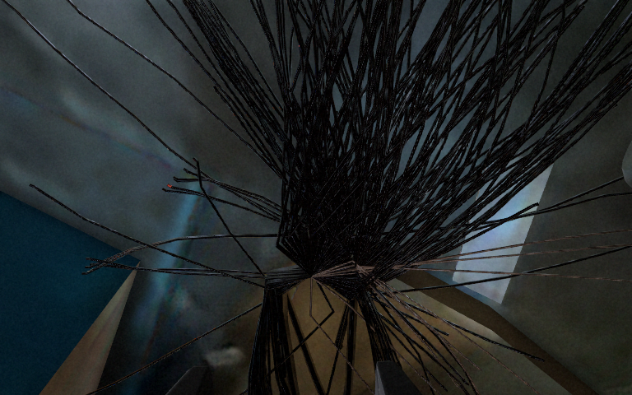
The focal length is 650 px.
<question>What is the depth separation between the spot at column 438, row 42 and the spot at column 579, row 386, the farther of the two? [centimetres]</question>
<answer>5.2 cm</answer>
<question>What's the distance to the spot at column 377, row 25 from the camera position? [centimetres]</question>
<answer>13.0 cm</answer>
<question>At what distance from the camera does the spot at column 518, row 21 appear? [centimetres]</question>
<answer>12.5 cm</answer>
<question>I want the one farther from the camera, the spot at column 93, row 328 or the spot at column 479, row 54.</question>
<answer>the spot at column 93, row 328</answer>
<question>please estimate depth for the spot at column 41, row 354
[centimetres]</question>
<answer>14.2 cm</answer>
